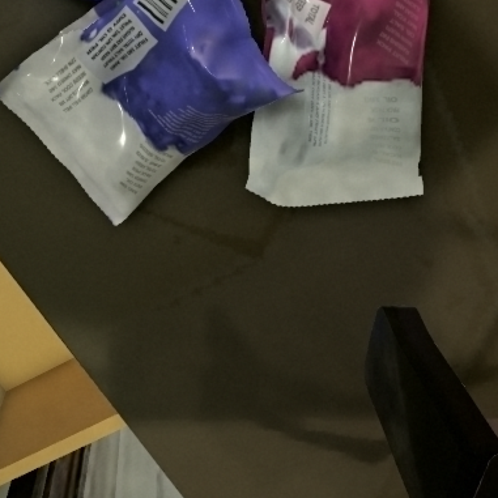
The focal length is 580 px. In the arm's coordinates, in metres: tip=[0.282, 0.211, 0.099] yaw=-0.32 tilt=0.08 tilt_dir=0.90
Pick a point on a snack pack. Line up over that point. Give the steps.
Snack pack: pixel (147, 119)
Where the gripper would land: (165, 156)
Offset right in the image ≈ -0.007 m
Offset up in the image ≈ 0.016 m
Image right, in the arm's axes = (cos(yaw), sin(yaw)) = (cos(-0.32), sin(-0.32)) = (0.949, -0.315)
Image up, in the arm's axes = (-sin(yaw), cos(yaw)) = (0.315, 0.949)
Move = offset right × image right + offset up × image up = -0.007 × (0.949, -0.315) + 0.016 × (0.315, 0.949) = (-0.002, 0.017) m
Goal = tip + move = (0.282, 0.211) + (-0.002, 0.017) = (0.280, 0.228) m
Length of the move = √((-0.002)² + 0.017²) = 0.017 m
Lined up already (within 0.02 m)? 0.017 < 0.02, so yes
